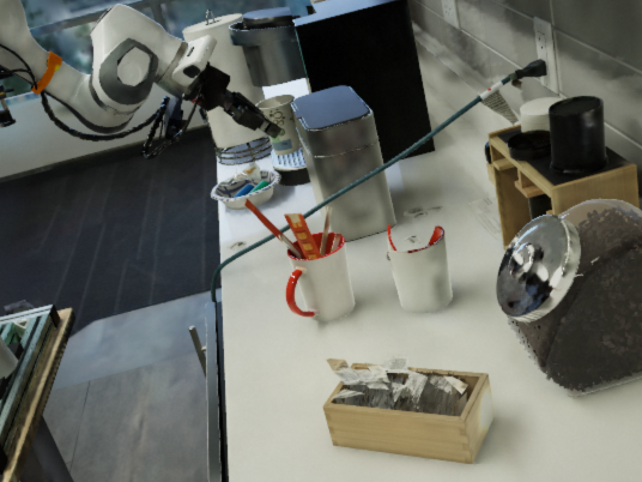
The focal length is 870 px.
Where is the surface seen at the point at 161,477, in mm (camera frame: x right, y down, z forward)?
(-460, 681, 2481)

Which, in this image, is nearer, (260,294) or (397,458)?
(397,458)

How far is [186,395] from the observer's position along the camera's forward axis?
112.04 inches

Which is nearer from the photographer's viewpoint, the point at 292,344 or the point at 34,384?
the point at 292,344

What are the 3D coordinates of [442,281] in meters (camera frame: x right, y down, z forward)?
(0.176, 0.058, 1.255)

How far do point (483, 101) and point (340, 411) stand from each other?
2.093 ft

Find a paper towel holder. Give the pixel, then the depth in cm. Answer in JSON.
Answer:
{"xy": [219, 157], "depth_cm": 211.8}

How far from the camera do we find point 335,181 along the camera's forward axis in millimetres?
1506

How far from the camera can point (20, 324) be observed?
5.836 ft

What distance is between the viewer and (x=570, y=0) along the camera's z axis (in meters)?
1.233

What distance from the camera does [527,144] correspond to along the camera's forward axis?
1.238 m

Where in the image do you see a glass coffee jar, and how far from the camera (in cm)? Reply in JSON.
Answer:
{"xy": [635, 321], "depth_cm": 98.6}

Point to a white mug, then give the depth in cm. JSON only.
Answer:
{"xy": [429, 295], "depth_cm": 125.5}

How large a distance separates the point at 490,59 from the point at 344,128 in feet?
1.431

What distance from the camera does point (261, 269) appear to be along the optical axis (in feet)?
5.045

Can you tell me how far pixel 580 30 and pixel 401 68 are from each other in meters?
0.597

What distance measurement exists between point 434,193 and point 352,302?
0.417 m

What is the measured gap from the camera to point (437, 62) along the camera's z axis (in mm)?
2154

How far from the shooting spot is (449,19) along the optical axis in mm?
1968
